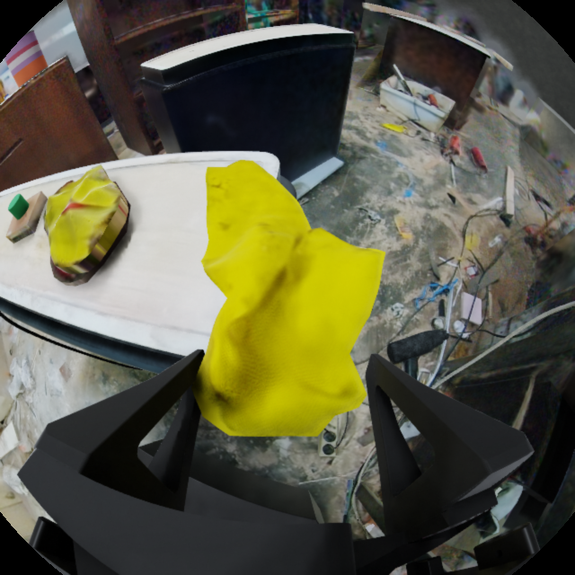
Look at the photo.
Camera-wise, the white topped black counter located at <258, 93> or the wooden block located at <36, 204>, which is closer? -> The wooden block.
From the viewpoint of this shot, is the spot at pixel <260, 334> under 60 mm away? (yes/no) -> No.
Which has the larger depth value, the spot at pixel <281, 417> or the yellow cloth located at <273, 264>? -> The yellow cloth located at <273, 264>.
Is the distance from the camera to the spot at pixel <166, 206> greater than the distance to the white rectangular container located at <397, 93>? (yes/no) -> No.
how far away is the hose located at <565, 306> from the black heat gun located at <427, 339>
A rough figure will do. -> 52 cm.
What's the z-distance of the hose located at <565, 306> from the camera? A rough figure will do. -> 27 cm.
